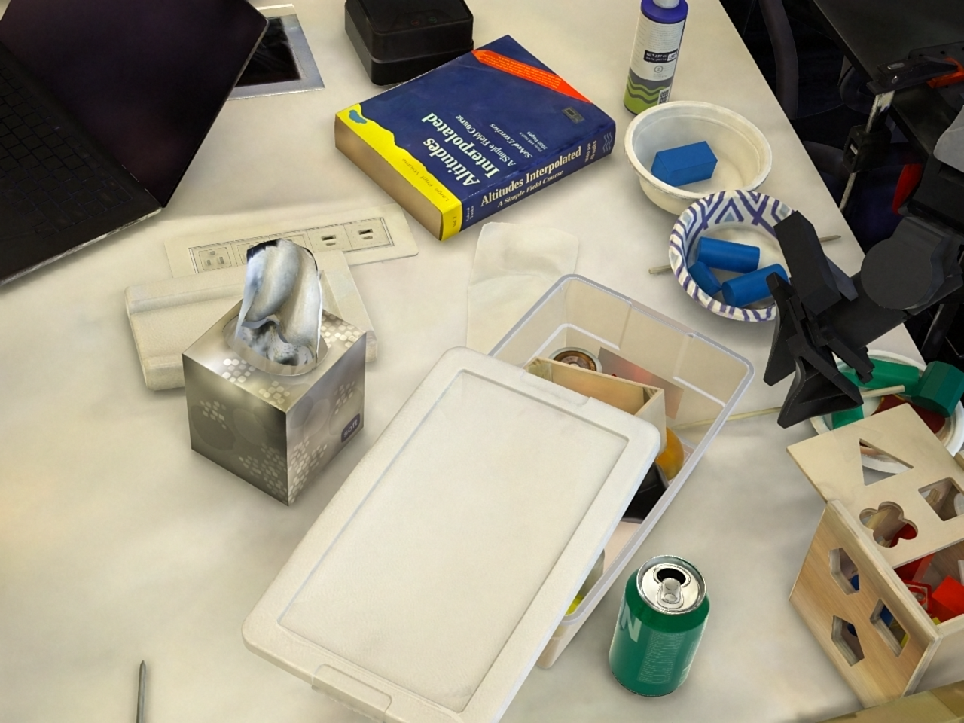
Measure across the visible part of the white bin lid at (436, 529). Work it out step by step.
Actual size ≈ 20.7 cm
Endpoints: (349, 475), (567, 609)
Apparent size = sqrt((567 - 349)^2 + (609 - 475)^2) = 256 px
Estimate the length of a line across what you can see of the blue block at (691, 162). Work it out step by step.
Actual size ≈ 6.9 cm
Endpoints: (652, 172), (716, 157)
Apparent size = sqrt((716 - 652)^2 + (172 - 157)^2) = 66 px
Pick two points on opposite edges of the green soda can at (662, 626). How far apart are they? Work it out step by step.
Actual size ≈ 6.6 cm
Endpoints: (618, 615), (701, 636)
Apparent size = sqrt((701 - 618)^2 + (636 - 615)^2) = 86 px
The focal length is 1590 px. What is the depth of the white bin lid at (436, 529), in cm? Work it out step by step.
Depth = focal length * actual size / apparent size = 1590 * 20.7 / 256 = 128.6 cm
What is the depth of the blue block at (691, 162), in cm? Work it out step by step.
Depth = focal length * actual size / apparent size = 1590 * 6.9 / 66 = 166.2 cm
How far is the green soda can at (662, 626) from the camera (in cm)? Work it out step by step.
Depth = focal length * actual size / apparent size = 1590 * 6.6 / 86 = 122.0 cm
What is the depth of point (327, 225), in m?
1.61
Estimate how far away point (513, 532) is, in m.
1.23
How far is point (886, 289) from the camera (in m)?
1.26
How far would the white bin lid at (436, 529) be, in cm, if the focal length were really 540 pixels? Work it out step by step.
Depth = focal length * actual size / apparent size = 540 * 20.7 / 256 = 43.7 cm
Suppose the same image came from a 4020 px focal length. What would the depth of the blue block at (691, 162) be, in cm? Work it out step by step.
Depth = focal length * actual size / apparent size = 4020 * 6.9 / 66 = 420.3 cm
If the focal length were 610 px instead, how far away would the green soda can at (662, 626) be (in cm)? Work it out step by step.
Depth = focal length * actual size / apparent size = 610 * 6.6 / 86 = 46.8 cm
